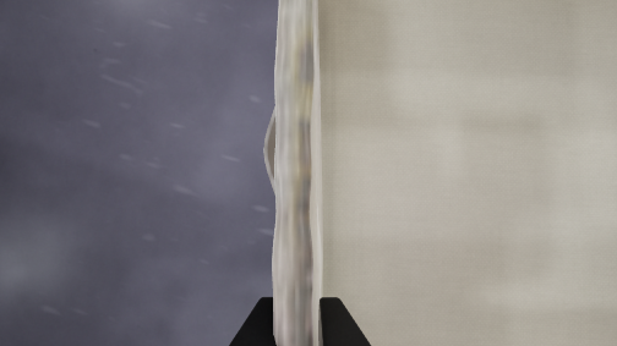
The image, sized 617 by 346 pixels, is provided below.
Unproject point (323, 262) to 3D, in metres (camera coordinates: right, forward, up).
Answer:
(0.007, 0.196, -0.039)

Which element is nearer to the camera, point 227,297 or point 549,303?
point 549,303

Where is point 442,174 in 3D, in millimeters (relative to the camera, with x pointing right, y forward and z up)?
(59, 200, -1)

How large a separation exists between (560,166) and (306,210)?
166 mm

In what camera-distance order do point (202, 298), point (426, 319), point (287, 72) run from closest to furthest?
point (287, 72) < point (426, 319) < point (202, 298)

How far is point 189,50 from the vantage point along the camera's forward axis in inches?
45.03

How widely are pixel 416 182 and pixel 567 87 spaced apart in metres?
0.081

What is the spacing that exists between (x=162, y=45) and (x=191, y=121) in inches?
8.38

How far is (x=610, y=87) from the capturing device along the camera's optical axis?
20.6cm

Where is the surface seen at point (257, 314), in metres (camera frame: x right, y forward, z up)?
(-0.009, 0.084, -0.026)

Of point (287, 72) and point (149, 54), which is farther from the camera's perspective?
point (149, 54)

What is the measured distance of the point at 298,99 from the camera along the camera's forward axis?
79 millimetres

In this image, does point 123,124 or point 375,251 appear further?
point 123,124

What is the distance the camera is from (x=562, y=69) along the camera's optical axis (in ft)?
0.676

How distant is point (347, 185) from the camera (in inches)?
7.83

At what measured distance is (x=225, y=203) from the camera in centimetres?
110.8

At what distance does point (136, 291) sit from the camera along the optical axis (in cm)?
108.4

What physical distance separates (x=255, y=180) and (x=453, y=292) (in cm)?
94.1

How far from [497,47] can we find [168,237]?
1.012 m

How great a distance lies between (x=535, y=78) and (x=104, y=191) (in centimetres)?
108.8

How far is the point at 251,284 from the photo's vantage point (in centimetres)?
109.1

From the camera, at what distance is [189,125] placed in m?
1.125

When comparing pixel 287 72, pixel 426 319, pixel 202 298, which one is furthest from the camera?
pixel 202 298
